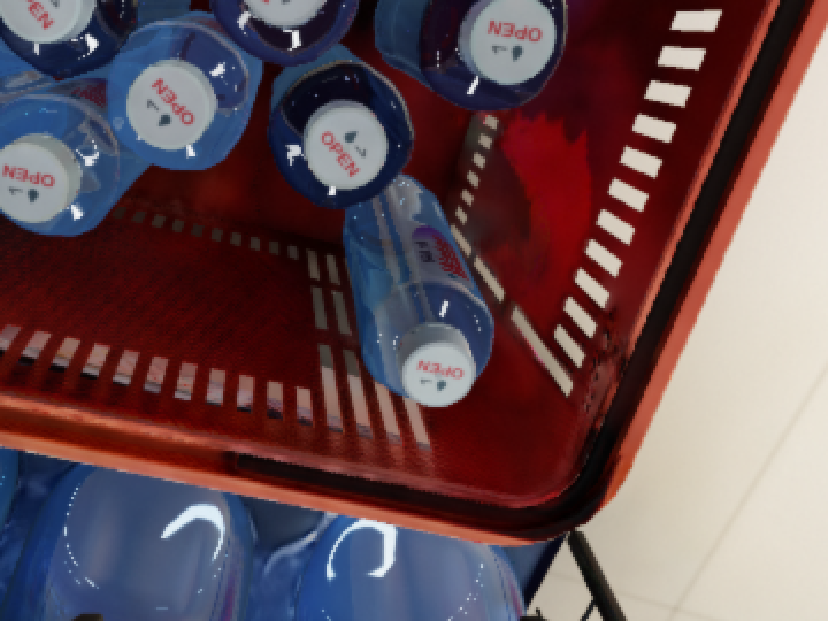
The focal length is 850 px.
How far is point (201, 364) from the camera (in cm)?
40.1
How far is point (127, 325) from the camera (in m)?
0.417
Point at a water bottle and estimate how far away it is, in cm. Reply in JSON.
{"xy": [316, 134], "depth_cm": 31.9}
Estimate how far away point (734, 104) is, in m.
0.301
